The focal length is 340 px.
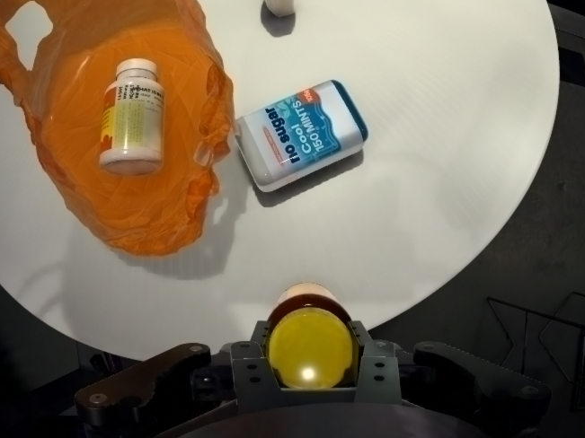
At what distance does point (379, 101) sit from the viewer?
290 mm

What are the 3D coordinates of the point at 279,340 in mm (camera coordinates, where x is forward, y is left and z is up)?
(147, 6, -55)

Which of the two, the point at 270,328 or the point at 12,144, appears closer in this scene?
the point at 270,328

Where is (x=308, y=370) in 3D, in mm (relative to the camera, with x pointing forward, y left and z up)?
(145, -7, -69)

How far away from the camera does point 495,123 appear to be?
284 millimetres

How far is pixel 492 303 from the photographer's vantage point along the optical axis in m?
1.26

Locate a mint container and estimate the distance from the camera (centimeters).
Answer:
(281,141), 24.5 centimeters

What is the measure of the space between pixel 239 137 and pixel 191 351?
0.17 metres

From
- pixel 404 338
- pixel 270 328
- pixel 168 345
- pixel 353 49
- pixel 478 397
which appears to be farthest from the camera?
pixel 404 338

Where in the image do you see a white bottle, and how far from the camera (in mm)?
(138, 97), 244 mm

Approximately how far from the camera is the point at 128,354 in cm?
27.6

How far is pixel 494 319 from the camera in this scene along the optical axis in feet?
4.12

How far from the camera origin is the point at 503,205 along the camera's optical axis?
0.28m

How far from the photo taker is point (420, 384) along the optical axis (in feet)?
0.37

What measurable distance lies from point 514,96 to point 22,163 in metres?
0.54

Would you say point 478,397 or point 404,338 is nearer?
point 478,397

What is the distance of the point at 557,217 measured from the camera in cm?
127.3

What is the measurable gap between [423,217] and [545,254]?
1.45m

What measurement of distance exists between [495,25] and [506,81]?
76mm
